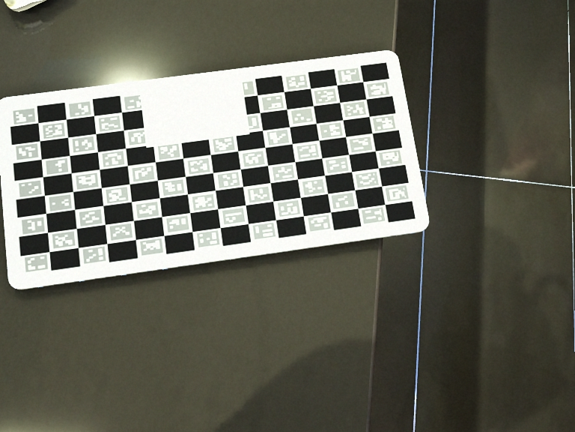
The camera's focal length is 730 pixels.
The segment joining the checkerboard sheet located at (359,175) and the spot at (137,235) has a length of 0.15 m.
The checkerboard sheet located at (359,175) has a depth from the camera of 0.49 m.
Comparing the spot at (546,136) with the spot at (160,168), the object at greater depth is the spot at (546,136).
